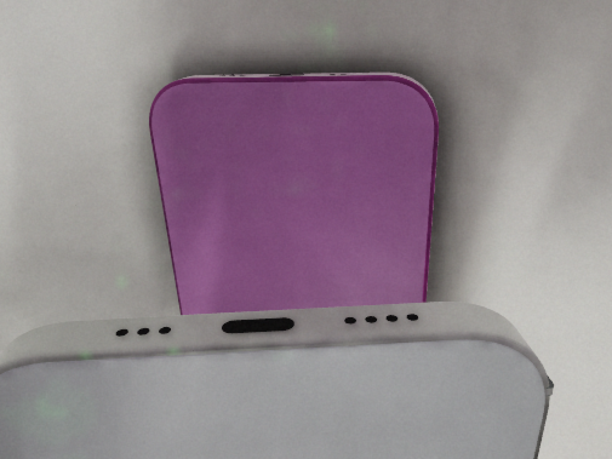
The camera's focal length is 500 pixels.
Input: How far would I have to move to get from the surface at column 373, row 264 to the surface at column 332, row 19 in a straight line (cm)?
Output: The real-world distance between the surface at column 373, row 264 and the surface at column 332, row 19 is approximately 6.2 cm.
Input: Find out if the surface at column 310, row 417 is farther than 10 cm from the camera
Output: nope
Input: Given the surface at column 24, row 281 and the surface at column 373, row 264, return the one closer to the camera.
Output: Between the surface at column 24, row 281 and the surface at column 373, row 264, the lens is nearest to the surface at column 373, row 264.
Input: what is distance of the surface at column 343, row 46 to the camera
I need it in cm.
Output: The surface at column 343, row 46 sits 12.6 cm from the camera.
